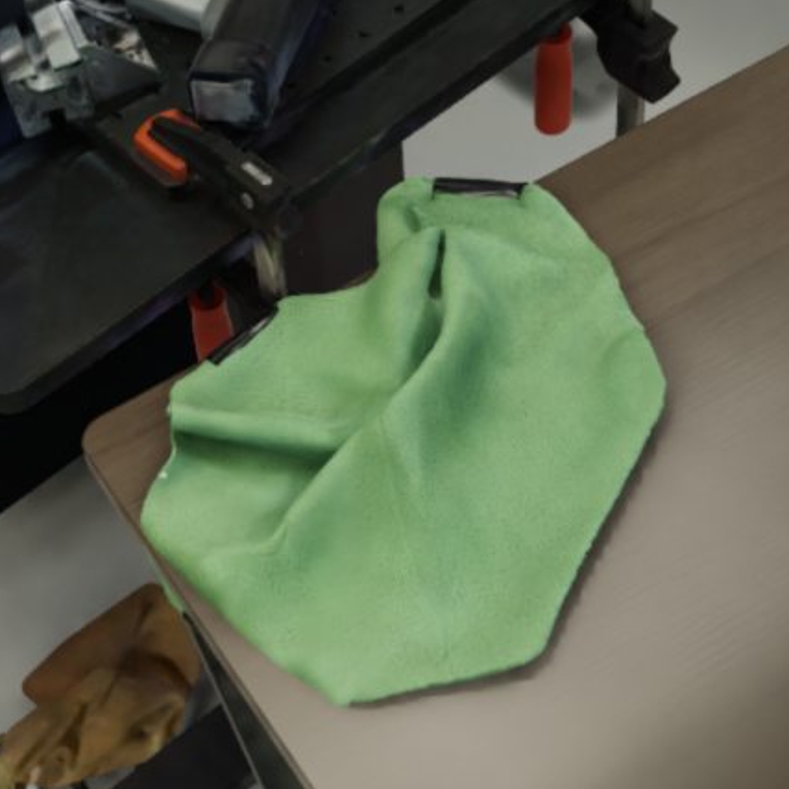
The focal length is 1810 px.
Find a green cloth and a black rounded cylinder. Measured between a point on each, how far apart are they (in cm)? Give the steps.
Green cloth: pixel (490, 368), depth ≈ 86.6 cm
Black rounded cylinder: pixel (230, 23), depth ≈ 89.6 cm
Gap across the image ≈ 21.3 cm
Depth gap = 89.6 - 86.6 = 3.0 cm
Straight-line distance = √(gap across the image² + depth gap²) = √(21.3² + 3.0²) = 21.5 cm
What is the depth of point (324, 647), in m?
0.802
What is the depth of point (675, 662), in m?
0.780
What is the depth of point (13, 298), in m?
0.904
